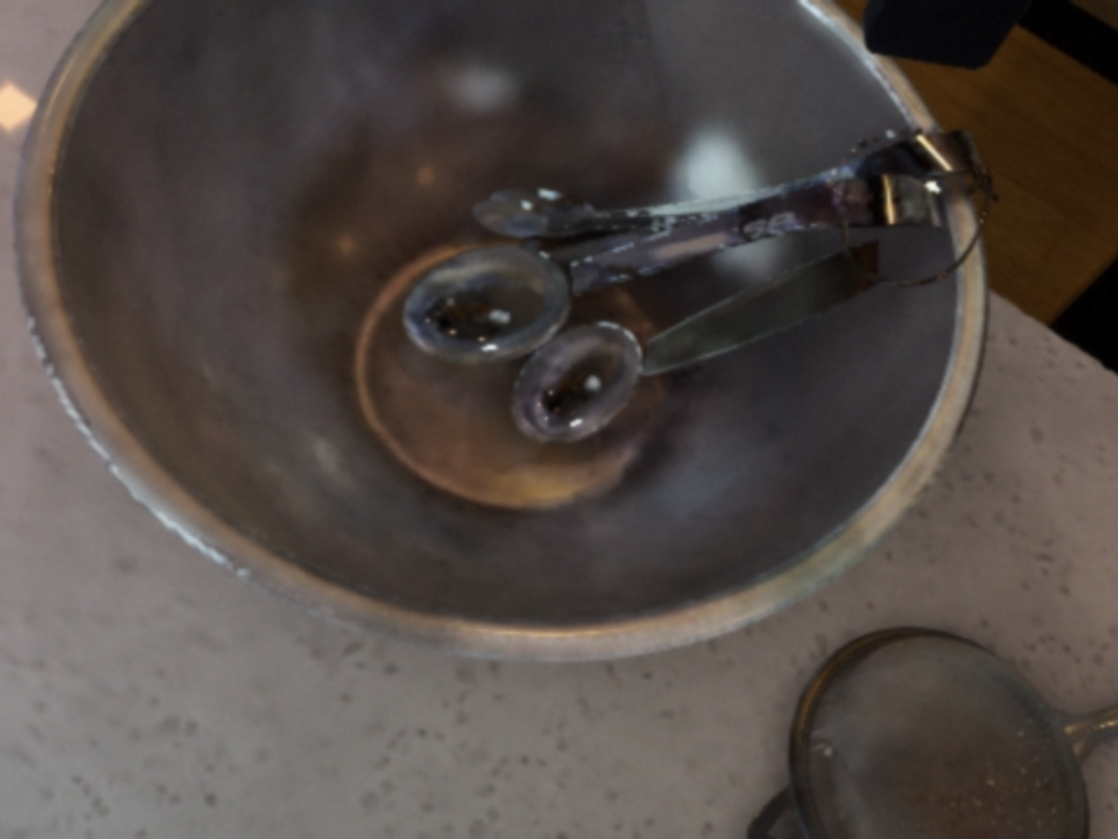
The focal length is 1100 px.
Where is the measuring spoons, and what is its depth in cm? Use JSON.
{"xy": [515, 308], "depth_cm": 29.4}
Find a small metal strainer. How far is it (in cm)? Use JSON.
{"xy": [946, 760], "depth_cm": 24.9}
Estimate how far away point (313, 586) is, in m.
0.182
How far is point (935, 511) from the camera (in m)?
0.304
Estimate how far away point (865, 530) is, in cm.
20.9
